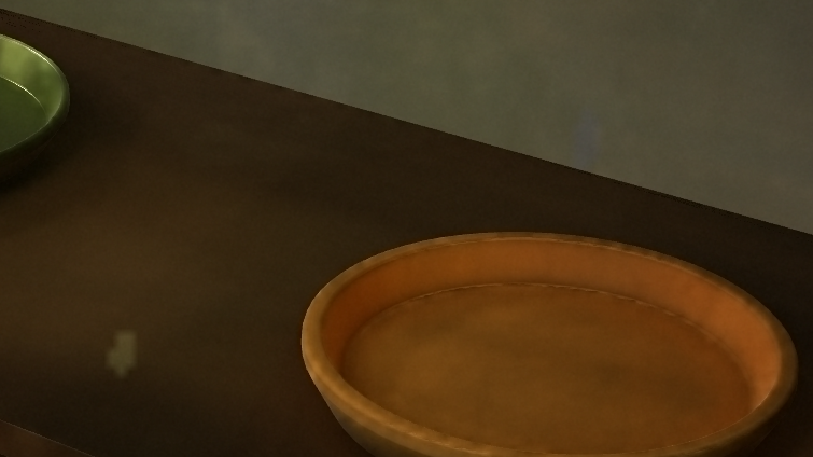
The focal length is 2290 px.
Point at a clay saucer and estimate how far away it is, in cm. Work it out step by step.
Position in the image: (659, 374)
Edge pixels: (301, 345), (794, 395)
Span in pixels = sqrt((794 - 301)**2 + (395 - 345)**2) = 496 px
True span ~ 17.4 cm
Depth = focal length * true span / span in pixels = 2290 * 17.4 / 496 = 80.3 cm
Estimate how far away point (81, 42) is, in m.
1.156
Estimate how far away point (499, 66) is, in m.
1.042
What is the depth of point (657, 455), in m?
0.761
